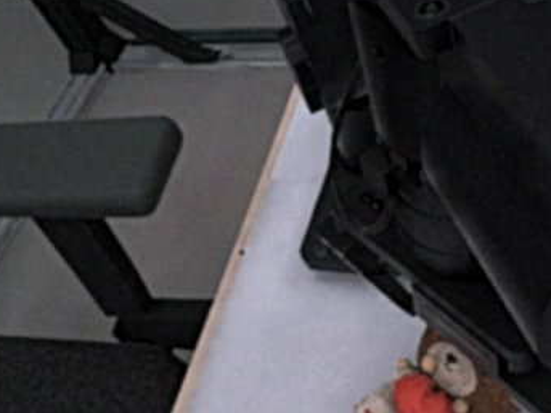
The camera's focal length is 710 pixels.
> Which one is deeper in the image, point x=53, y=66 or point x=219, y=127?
point x=53, y=66
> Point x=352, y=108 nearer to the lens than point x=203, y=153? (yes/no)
yes
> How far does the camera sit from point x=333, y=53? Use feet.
approximately 1.2 feet
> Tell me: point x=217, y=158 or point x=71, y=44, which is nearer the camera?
point x=217, y=158
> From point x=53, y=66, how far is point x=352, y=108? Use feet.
approximately 5.4 feet
